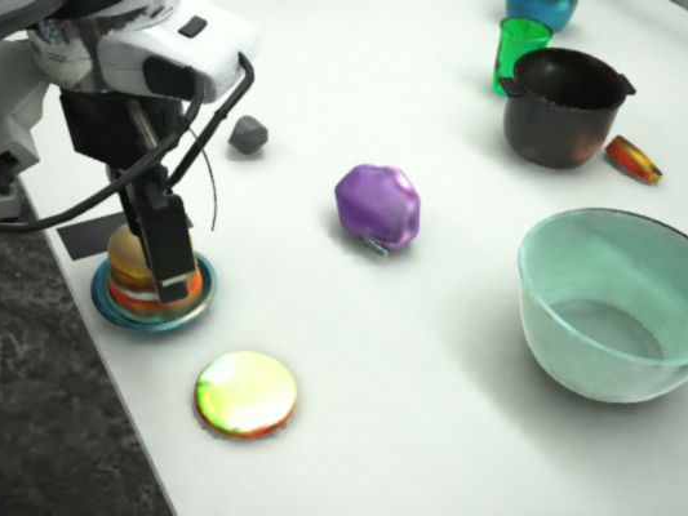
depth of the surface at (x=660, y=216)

about 76.7 cm

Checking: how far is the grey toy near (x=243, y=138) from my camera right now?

about 76.2 cm

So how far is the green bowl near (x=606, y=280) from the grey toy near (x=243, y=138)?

about 36.0 cm

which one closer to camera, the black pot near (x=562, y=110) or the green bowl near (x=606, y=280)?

the green bowl

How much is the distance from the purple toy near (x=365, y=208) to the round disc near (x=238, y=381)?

about 19.3 cm

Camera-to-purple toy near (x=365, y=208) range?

about 66.7 cm

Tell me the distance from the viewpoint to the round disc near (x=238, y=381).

about 55.7 cm

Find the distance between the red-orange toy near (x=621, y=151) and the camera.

about 81.6 cm

